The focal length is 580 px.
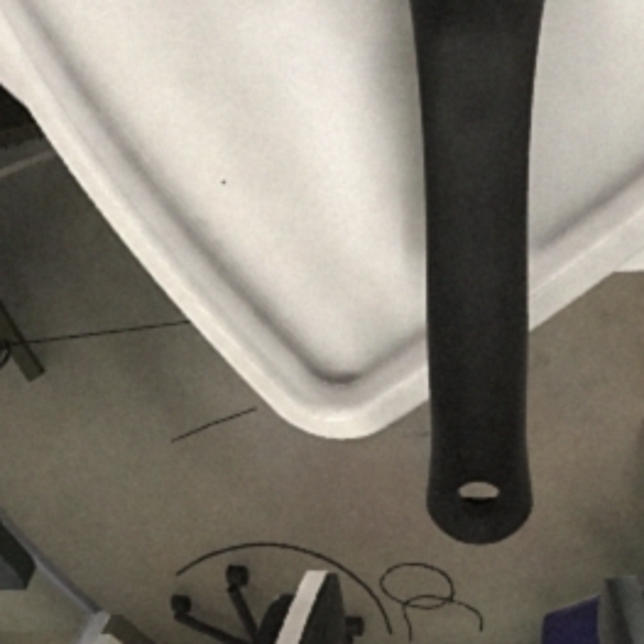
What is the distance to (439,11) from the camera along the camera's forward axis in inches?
4.59

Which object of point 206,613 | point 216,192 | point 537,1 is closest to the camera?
point 537,1

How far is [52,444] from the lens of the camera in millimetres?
1532

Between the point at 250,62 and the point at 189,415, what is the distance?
1.176m

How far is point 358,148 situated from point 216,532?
1.462 meters

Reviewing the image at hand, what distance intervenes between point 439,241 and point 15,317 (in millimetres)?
1458

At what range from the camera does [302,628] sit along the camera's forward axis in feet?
0.370

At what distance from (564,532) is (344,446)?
0.537 metres

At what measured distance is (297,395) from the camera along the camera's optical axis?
0.768 ft

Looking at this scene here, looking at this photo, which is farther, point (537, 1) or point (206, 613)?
point (206, 613)

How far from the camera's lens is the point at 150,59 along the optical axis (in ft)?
0.697

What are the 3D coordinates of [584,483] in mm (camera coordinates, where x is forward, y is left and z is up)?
(1126, -528, -366)

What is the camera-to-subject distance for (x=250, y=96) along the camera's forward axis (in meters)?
0.207

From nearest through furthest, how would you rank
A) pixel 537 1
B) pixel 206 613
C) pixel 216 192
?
pixel 537 1 < pixel 216 192 < pixel 206 613

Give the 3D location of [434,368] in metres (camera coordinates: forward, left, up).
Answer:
(0.143, -0.027, -0.012)

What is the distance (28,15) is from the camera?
0.213 metres

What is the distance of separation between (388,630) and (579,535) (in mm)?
661

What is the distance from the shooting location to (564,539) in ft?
3.998

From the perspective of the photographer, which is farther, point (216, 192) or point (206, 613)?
point (206, 613)

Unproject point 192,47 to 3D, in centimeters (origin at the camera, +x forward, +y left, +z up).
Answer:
(20.5, 5.5, 10.1)

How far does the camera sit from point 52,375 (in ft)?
4.579

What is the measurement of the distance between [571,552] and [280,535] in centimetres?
70.0
